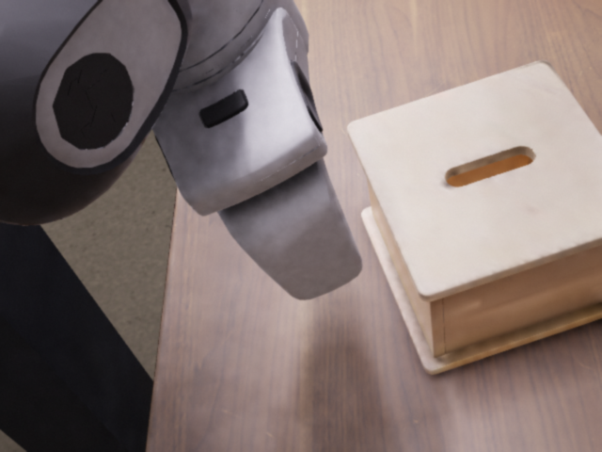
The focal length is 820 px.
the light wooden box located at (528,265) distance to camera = 48 centimetres
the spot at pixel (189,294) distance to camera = 64 centimetres
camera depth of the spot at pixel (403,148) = 55 centimetres
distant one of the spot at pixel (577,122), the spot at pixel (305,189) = the spot at pixel (577,122)
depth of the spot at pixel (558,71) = 71 centimetres
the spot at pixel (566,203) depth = 50 centimetres
